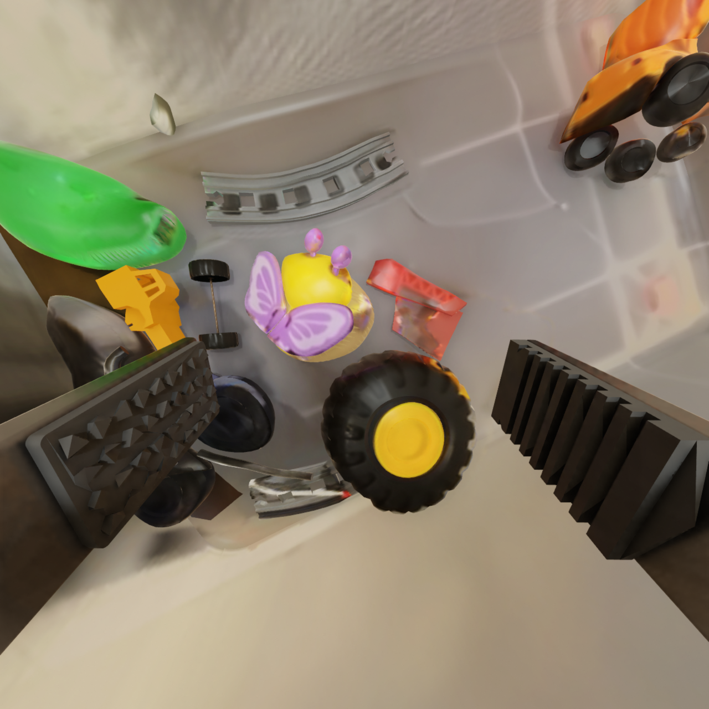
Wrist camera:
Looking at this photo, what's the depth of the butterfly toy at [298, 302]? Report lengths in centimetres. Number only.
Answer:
11.9
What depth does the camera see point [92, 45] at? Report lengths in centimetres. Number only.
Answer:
9.9
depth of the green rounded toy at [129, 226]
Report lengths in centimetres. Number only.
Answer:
11.3
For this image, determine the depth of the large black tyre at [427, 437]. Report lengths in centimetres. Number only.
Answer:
13.1
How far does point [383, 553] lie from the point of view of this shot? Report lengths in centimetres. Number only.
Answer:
13.1
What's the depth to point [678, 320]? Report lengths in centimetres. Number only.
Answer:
19.0
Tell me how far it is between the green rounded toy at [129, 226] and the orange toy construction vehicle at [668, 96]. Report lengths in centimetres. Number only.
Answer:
26.4
